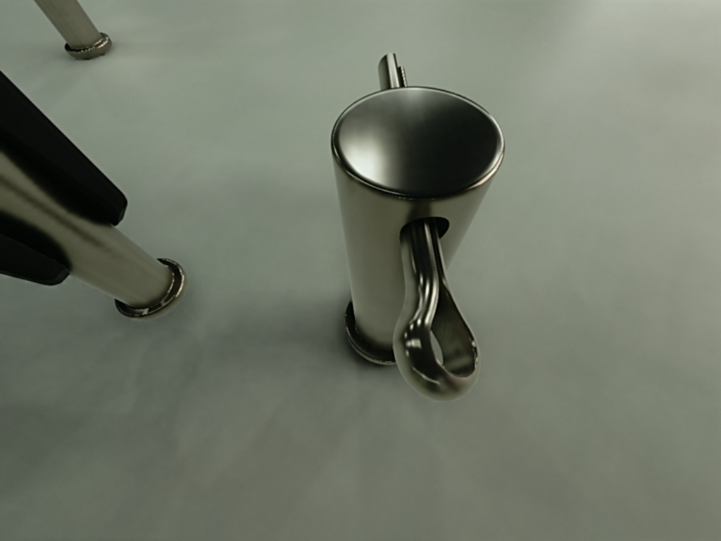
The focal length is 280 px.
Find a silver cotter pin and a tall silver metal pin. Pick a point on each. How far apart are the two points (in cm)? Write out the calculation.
Silver cotter pin: pixel (422, 244), depth ≈ 2.9 cm
Tall silver metal pin: pixel (67, 17), depth ≈ 15.8 cm
Offset in the image plane ≈ 21.8 cm
Depth offset = 15.8 - 2.9 = 12.9 cm
Straight-line distance = √(offset in the image plane² + depth offset²) = √(21.8² + 12.9²) = 25.3 cm
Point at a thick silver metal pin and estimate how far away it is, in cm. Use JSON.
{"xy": [411, 131], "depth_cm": 3.1}
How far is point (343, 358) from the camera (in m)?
0.08
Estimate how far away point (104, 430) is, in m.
0.08
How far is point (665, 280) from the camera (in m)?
0.09
